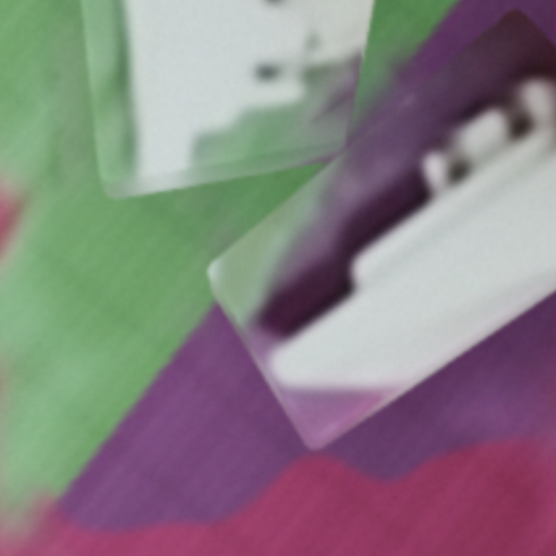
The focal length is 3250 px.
What is the distance between the camera and the loose switch @ (224,38), in cm?
43.3
The spot at pixel (153,158) is how far from the camera, in cm?
43.1
Tell me the distance from the viewpoint to the spot at pixel (360,184). Use cm.
42.9
What depth would a depth sensor at the camera report for the spot at pixel (347,216), in cm?
42.9
